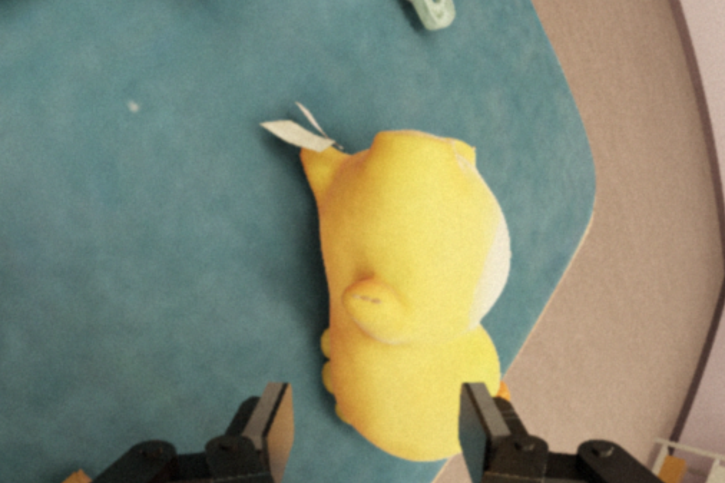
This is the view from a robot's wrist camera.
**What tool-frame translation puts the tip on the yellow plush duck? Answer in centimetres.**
right: 0.8, then up: 2.0, then forward: 8.9

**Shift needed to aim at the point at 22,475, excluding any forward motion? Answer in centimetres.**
left: 18.9, then down: 7.9

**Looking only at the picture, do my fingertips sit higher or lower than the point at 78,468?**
higher

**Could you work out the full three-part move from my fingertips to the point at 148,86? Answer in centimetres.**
left: 12.0, then up: 12.1, then forward: 11.0

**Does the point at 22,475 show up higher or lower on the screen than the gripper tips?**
lower

